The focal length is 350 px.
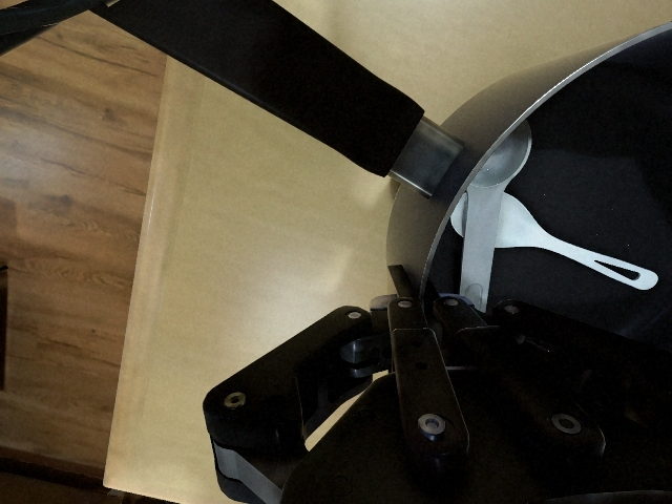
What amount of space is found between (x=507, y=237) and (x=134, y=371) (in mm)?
314

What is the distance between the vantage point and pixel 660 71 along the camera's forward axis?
0.581ft

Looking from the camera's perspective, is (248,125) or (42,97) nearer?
(248,125)

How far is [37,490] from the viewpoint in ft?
4.318

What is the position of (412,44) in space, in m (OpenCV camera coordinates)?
(0.047, -0.129, 0.221)

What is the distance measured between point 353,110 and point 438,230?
0.171 ft

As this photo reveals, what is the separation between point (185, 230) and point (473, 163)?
213 millimetres

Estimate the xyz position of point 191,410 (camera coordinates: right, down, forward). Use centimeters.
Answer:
(-13.1, 14.4, 32.2)

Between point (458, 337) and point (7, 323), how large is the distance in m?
1.574

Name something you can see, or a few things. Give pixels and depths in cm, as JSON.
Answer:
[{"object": "white spoon", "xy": [512, 232], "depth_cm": 21.5}]

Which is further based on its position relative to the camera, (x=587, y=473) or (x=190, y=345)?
(x=190, y=345)

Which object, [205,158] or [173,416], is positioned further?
[173,416]

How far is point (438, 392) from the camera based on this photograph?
76 millimetres

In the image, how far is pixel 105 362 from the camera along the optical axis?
1235 millimetres

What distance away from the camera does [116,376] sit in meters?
1.255

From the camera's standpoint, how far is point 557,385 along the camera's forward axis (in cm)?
7.6

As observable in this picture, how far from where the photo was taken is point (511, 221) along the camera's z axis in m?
0.213

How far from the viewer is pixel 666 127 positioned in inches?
7.83
